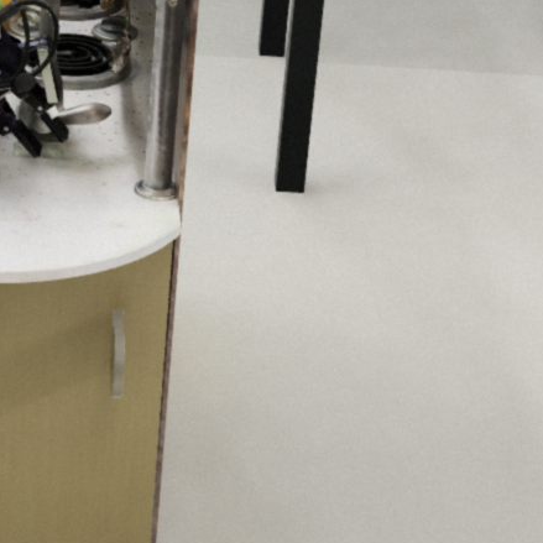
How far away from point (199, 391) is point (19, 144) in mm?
813

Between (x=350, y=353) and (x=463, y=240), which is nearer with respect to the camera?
(x=350, y=353)

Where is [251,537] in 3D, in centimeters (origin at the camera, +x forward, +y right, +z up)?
(268.6, -2.4, -31.7)

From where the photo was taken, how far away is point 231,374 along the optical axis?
3.02 meters

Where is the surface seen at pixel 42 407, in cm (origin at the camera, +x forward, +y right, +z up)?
(226.7, -23.1, -13.7)

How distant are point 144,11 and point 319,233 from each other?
870mm

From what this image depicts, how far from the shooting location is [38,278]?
6.666ft

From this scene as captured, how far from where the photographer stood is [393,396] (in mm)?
3011

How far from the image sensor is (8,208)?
213.3 centimetres

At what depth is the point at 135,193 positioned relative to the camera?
2186 mm

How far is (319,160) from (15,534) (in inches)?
56.87

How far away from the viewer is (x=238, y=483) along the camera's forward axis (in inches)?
109.78

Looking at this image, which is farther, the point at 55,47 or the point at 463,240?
the point at 463,240

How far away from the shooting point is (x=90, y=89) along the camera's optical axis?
2.40 m

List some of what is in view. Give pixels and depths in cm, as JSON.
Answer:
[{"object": "tap lever", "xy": [81, 116], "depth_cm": 221.3}]

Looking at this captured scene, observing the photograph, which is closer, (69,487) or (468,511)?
(69,487)

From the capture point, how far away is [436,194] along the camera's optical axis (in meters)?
3.58

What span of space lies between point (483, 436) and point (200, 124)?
1.01m
